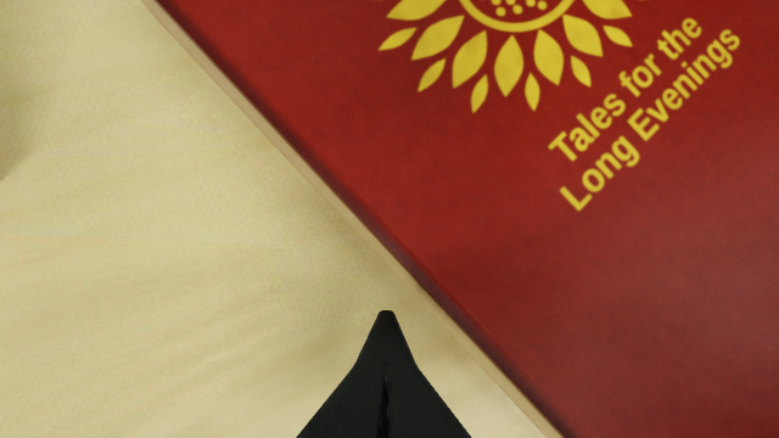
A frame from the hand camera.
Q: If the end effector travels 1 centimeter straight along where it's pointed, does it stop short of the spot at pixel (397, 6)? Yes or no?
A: yes
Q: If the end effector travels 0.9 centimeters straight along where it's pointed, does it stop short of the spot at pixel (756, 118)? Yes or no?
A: yes
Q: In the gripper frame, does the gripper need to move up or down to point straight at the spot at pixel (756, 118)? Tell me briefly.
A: Move up.
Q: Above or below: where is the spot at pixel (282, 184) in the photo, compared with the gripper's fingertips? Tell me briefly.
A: In the photo, the spot at pixel (282, 184) is above the gripper's fingertips.
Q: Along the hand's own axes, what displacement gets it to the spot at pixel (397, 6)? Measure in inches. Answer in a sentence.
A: Move the gripper 0.1 inches right, 3.7 inches up and 1.1 inches forward.
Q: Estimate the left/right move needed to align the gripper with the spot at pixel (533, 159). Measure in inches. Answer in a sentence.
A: Laterally, the spot at pixel (533, 159) lies away from the gripper tips by 1.6 inches right.
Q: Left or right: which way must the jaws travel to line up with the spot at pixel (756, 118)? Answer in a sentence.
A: To bring the tool in line with the spot at pixel (756, 118), nudge it right.
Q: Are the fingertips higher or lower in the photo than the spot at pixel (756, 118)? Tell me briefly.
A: The fingertips are lower in the photo.
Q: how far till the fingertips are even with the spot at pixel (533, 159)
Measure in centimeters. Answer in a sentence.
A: Projected onto the approach axis, the distance from the fingertips to the spot at pixel (533, 159) comes to 0.7 centimeters.
